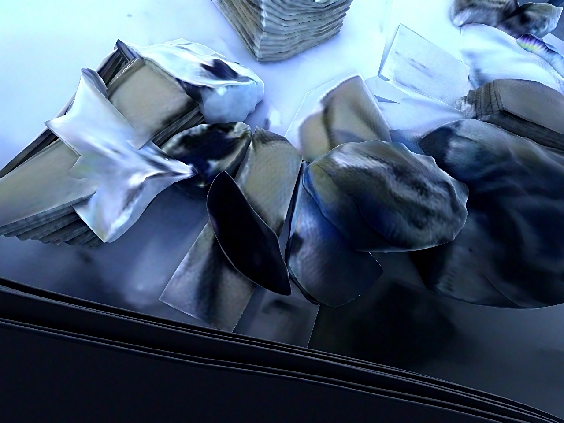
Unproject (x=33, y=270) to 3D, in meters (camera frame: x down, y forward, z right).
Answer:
(0.061, 0.197, -0.256)

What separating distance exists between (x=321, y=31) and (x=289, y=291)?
0.393m

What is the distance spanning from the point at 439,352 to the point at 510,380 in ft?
0.473

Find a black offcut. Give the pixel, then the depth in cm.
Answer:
[258,244], 18.0 cm

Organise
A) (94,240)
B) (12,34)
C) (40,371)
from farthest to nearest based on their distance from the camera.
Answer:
(12,34) > (94,240) > (40,371)

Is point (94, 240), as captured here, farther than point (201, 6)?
No

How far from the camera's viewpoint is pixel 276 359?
84mm

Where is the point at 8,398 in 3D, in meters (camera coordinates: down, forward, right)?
(0.057, 0.059, -0.084)

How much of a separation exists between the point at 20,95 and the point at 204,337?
0.364 meters

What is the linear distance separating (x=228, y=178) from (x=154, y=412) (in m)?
0.156

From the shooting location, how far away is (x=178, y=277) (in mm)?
201

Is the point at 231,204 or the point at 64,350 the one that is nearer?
the point at 64,350

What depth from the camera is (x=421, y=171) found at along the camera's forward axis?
0.227 meters

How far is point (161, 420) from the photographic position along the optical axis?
64 millimetres

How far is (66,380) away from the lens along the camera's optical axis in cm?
6.2

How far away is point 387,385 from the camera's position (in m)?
0.091

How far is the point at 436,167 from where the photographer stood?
25.2cm

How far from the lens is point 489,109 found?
1.096 feet
